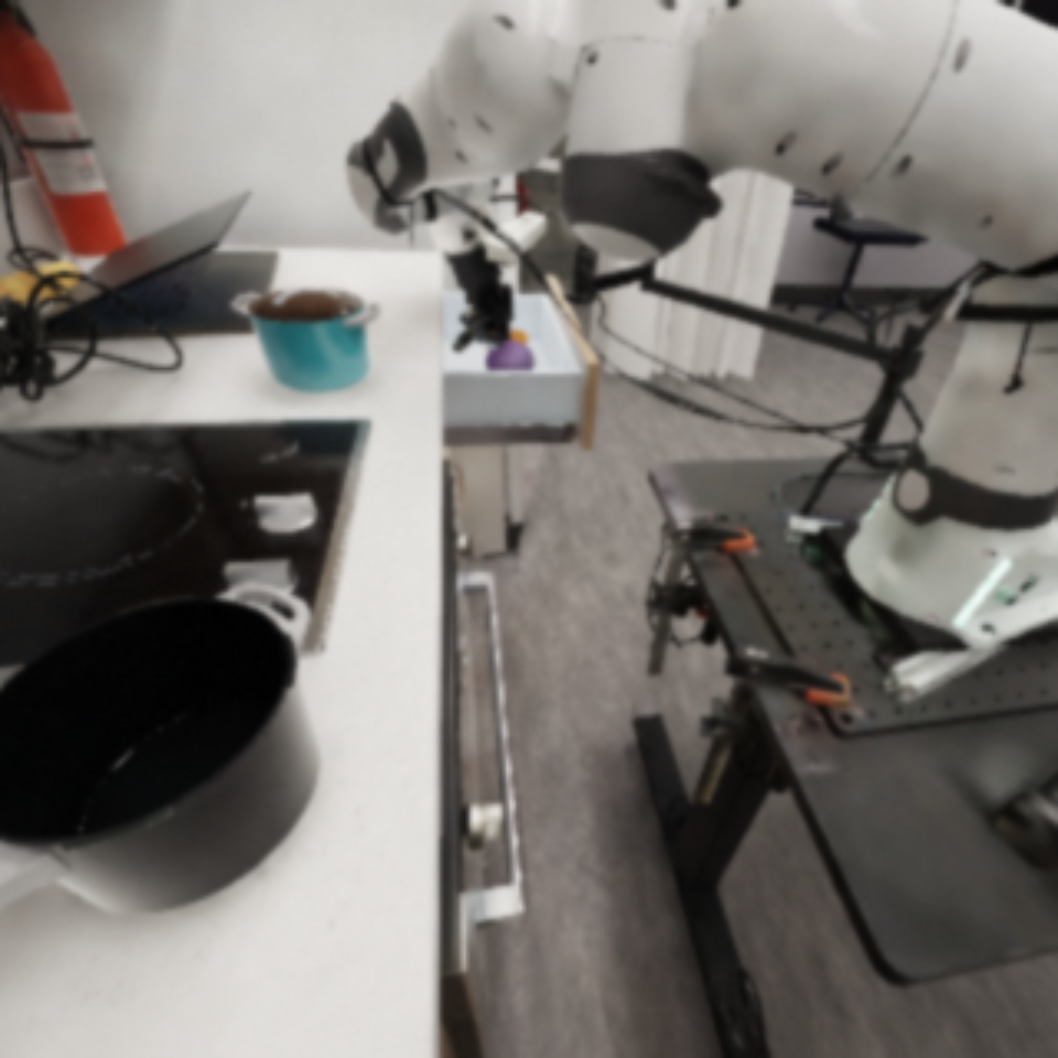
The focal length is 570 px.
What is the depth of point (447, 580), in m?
0.60
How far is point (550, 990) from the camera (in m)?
0.93
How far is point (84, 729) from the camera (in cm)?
26.8
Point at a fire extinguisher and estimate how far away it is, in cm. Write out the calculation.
Location: (57, 166)
Edge pixels: (13, 141), (75, 112)
Size in the image = sqrt((75 - 13)^2 + (141 - 112)^2) = 68 px
True size ≈ 9.6 cm
Distance = focal length * true size / size in the image = 570 * 9.6 / 68 = 80.5 cm
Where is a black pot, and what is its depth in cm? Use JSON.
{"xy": [183, 772], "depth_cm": 28.6}
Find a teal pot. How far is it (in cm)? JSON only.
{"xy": [342, 342], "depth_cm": 58.9}
